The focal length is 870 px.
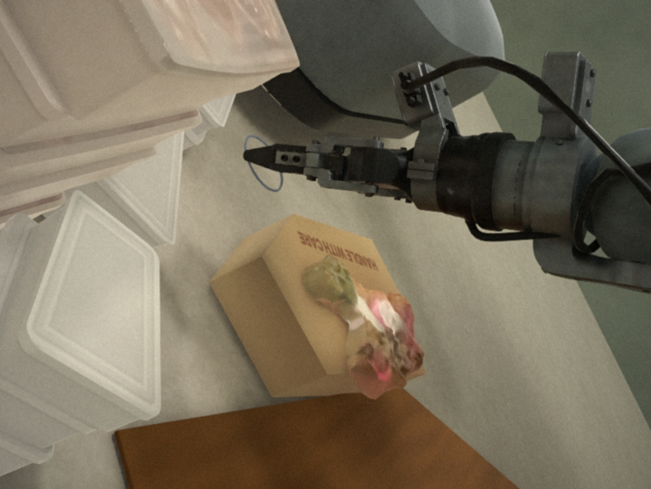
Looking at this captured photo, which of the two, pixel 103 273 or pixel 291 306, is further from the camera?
pixel 291 306

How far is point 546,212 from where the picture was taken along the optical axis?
1.831ft

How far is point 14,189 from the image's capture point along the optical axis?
1.450 ft

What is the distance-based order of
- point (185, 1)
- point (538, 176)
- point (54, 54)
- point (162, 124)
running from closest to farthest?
point (54, 54) → point (185, 1) → point (162, 124) → point (538, 176)

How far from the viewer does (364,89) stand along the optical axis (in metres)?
1.024

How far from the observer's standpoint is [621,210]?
0.528 metres

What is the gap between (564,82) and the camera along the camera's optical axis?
567 millimetres

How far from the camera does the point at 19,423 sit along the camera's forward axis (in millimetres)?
469

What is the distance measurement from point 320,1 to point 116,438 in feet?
1.748

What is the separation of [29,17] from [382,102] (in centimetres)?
77.2

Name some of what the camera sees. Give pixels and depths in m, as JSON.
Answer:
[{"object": "small brown printed carton", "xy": [290, 331], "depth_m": 0.785}]

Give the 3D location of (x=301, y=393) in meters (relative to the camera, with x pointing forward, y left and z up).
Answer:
(0.833, 0.023, -0.142)

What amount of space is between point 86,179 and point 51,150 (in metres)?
0.136

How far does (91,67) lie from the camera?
1.158ft

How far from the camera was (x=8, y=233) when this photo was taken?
0.484 m

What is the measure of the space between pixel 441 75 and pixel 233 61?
17.5cm

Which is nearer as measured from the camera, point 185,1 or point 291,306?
point 185,1

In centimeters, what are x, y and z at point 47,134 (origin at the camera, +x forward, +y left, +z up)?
(39.8, 12.6, 5.0)
